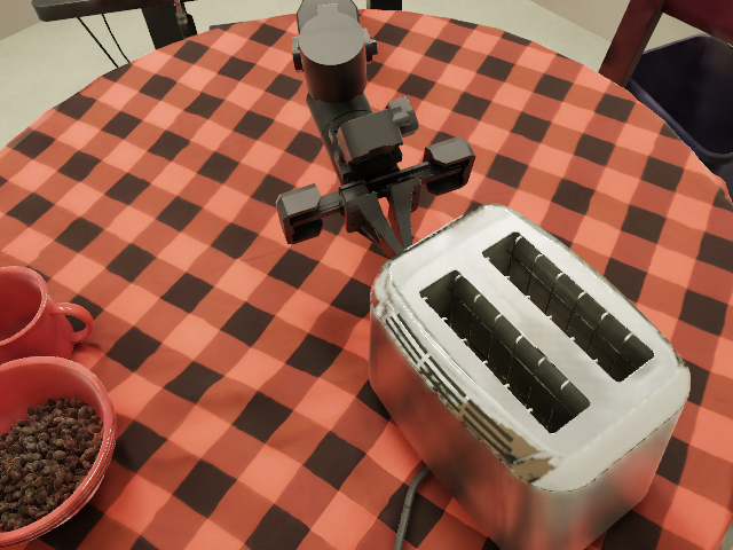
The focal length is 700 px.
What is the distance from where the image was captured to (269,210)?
0.805 metres

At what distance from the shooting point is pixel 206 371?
0.684 metres

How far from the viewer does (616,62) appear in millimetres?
1392

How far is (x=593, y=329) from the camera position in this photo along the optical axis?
0.494 m

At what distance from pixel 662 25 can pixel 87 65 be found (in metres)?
1.802

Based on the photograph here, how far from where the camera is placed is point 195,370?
68.6 cm

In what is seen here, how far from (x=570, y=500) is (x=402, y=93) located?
1.997 feet

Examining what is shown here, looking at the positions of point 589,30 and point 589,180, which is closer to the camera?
point 589,180

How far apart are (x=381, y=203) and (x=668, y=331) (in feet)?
1.085

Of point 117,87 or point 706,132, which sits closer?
point 117,87

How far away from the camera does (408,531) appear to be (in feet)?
1.917

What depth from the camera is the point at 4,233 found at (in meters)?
0.808

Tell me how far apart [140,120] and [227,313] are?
0.338m

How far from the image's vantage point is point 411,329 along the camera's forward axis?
485 mm

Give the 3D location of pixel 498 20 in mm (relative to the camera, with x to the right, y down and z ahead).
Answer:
(422, -813, 2232)

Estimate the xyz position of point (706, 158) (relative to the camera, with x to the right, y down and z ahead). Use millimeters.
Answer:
(637, -218, 1312)

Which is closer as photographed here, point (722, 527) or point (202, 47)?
point (722, 527)
